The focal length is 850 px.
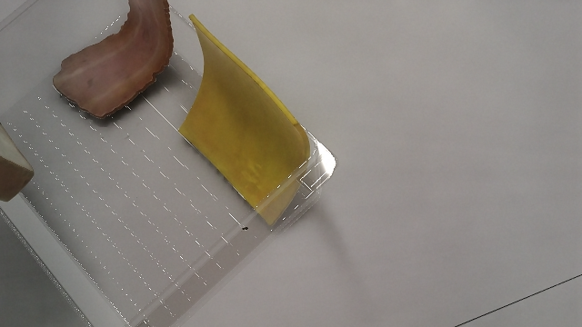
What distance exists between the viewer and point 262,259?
0.429 metres

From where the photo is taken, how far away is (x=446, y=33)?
0.463 metres

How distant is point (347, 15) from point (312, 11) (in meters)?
0.021

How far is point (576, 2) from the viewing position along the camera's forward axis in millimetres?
455

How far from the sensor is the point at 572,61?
1.444ft

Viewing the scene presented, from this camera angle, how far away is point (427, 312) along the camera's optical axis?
0.400 meters

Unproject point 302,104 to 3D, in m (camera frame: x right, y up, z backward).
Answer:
(0.006, 0.032, -0.462)

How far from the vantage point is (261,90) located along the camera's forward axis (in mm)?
390

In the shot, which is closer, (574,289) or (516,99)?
(574,289)

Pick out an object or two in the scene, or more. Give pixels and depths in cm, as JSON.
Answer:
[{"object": "bacon slice", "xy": [108, 80], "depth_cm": 48.7}, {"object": "yellow cheese slice", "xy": [234, 126], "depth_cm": 44.0}]

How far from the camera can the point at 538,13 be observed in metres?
0.456

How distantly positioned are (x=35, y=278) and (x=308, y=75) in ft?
0.599

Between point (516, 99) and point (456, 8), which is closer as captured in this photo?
point (516, 99)

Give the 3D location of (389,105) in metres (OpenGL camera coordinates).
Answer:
(0.052, 0.031, -0.451)

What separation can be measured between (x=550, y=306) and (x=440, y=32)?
16.1 centimetres

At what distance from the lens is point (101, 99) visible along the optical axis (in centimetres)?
48.3

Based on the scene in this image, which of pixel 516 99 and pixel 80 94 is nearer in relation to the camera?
pixel 516 99
